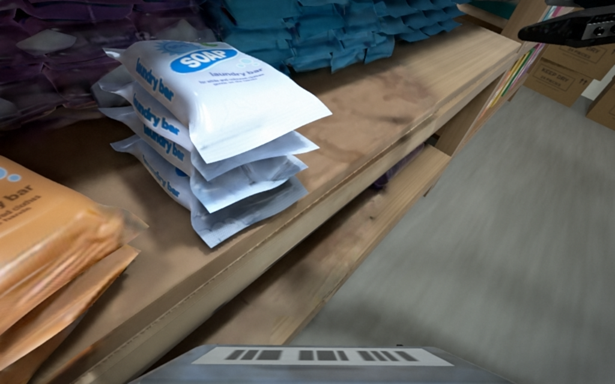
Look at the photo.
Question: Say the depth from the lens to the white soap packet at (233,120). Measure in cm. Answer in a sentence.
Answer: Measured from the camera, the white soap packet at (233,120) is 18.7 centimetres away.

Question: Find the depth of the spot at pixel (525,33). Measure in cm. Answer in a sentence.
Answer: The spot at pixel (525,33) is at a depth of 23.2 centimetres.

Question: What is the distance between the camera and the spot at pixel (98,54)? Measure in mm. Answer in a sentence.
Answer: From the lens, the spot at pixel (98,54) is about 277 millimetres away.

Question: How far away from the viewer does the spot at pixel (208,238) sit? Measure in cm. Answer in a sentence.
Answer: The distance between the lens and the spot at pixel (208,238) is 22.6 centimetres.

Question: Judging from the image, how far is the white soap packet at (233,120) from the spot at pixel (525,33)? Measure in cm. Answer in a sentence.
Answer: The real-world distance between the white soap packet at (233,120) and the spot at pixel (525,33) is approximately 20.3 centimetres.

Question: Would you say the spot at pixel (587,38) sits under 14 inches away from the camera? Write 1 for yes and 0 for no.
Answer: 1

